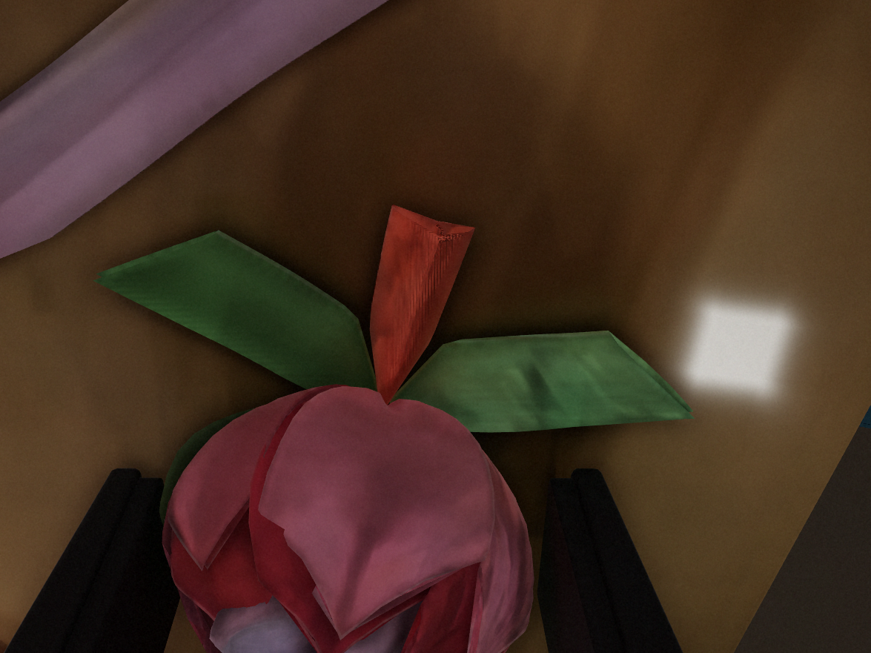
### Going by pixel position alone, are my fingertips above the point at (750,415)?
no

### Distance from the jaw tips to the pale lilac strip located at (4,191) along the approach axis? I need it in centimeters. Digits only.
1.7

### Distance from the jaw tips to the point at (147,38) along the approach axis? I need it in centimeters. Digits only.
1.9

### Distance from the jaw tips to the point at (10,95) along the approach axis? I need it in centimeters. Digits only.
1.9

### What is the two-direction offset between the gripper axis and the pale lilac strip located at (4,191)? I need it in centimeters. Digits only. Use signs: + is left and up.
4.8, 4.6

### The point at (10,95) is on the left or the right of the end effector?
left

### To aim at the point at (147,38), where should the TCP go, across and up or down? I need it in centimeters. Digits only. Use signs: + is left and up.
2.6, 6.6

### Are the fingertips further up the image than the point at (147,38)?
no

